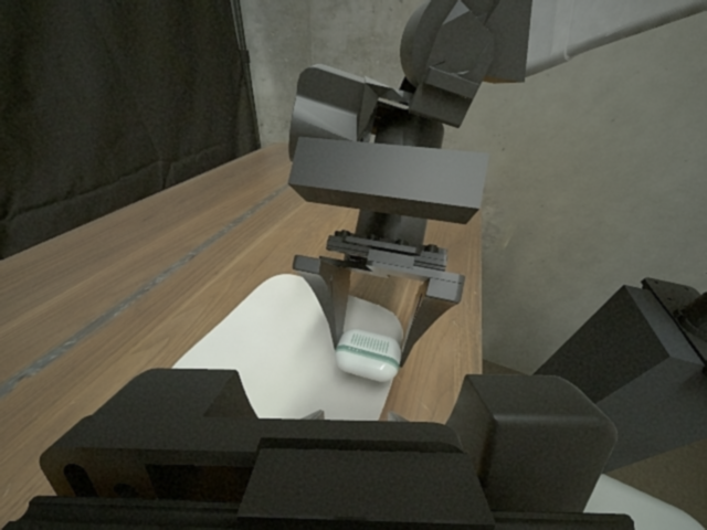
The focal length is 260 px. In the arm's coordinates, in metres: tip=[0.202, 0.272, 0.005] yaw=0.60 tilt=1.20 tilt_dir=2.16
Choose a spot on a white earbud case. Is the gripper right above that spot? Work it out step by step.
White earbud case: at (376, 357)
Spot straight below the gripper: (350, 463)
Gap right in the picture ≈ 0.018 m
Gap up in the picture ≈ 0.067 m
Picture right, in the arm's axes = (cos(yaw), sin(yaw)) = (cos(0.60), sin(0.60)) = (0.825, 0.565)
Picture up, in the arm's axes = (-sin(yaw), cos(yaw)) = (-0.565, 0.825)
Move = gap right × picture right + gap up × picture up = 0.018 × (0.825, 0.565) + 0.067 × (-0.565, 0.825) = (-0.023, 0.065) m
Goal = tip + move = (0.202, 0.272) + (-0.023, 0.065) = (0.179, 0.337) m
Length of the move = √((-0.023)² + 0.065²) = 0.069 m
Lined up (within 0.02 m)? 0.069 ≥ 0.02, so no
